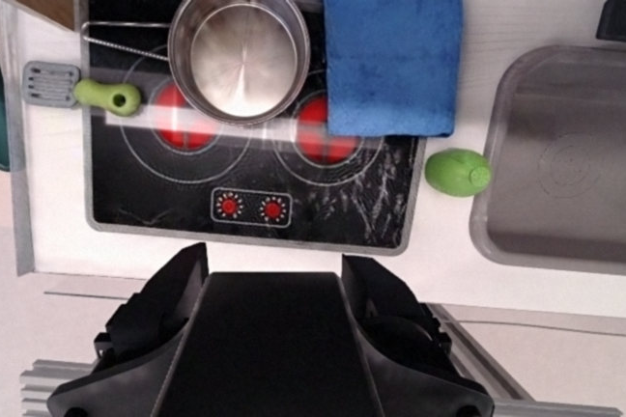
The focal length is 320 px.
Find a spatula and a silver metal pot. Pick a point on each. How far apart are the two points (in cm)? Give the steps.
Spatula: pixel (101, 96), depth ≈ 24.2 cm
Silver metal pot: pixel (219, 69), depth ≈ 25.0 cm
Offset in the image plane ≈ 8.9 cm
Depth offset = 25.0 − 24.2 = 0.8 cm
Total distance = √(offset in the image plane² + depth offset²) = √(8.9² + 0.8²) = 8.9 cm
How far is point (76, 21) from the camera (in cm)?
24.7
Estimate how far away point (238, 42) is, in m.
0.25
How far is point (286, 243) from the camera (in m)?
0.28
